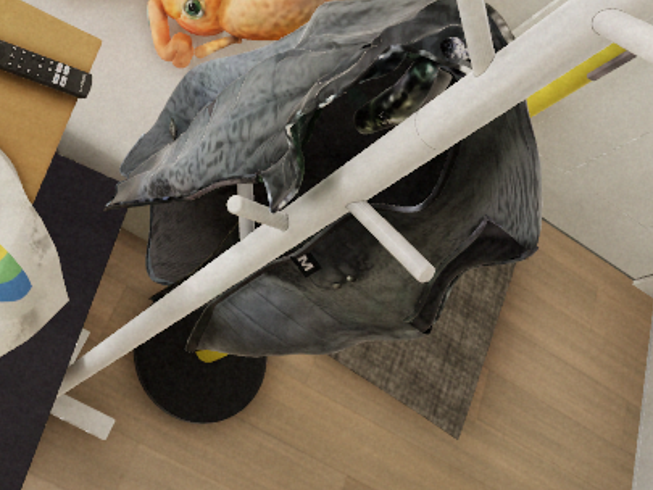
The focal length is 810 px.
1. How far away does the point at (73, 207) sit from the point where this was shot?
A) 0.85m
B) 1.46m
B)
2. How far from the camera would you say the point at (528, 5) is?
A) 1.13m
B) 1.95m
B)
3. Which is farther from the spot the photo was taken from, the point at (200, 200) or the point at (552, 15)?
A) the point at (200, 200)
B) the point at (552, 15)
A)
4. What's the as-the-crow-flies distance from the point at (321, 316) to the point at (552, 15)?
A) 0.27m
B) 0.48m
C) 0.85m
B)
5. Compute the norm of the vector from the point at (460, 361) to the point at (247, 144).
A) 1.65m
B) 1.08m
C) 0.70m
A)
